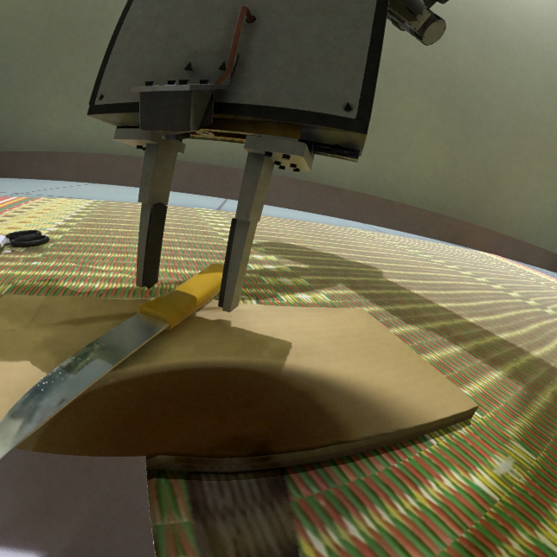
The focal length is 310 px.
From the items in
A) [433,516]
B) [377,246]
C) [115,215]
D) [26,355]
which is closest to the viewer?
[433,516]

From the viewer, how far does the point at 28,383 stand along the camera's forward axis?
83 mm

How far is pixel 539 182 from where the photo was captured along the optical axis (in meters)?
1.14

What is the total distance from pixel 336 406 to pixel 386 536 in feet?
0.18

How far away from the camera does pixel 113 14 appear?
2.494ft

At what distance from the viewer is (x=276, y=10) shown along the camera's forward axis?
109mm

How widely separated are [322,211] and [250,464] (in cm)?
106.2

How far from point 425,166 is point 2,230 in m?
1.28

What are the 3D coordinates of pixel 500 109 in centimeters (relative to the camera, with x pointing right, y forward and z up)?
(99.9, 101.2, 77.4)

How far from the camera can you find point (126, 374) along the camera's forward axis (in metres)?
0.11

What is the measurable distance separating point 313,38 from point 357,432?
0.16 m

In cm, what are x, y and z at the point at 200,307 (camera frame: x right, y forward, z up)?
(-4.5, 17.5, -1.7)

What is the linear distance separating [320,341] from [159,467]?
10.5 cm

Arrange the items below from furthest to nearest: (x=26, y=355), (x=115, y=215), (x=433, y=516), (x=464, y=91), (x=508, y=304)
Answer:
(x=464, y=91)
(x=115, y=215)
(x=508, y=304)
(x=26, y=355)
(x=433, y=516)

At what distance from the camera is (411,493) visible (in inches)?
3.20

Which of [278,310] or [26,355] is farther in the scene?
[278,310]

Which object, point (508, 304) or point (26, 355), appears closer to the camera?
point (26, 355)

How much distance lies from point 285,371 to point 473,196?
137.2 centimetres

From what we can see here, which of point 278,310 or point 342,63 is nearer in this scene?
point 342,63

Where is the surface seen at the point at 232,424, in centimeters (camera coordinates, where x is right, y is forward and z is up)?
(-1.6, 9.4, -4.8)

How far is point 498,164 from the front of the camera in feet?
3.60

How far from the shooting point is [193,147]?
982 millimetres

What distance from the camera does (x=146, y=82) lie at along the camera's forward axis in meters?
0.10
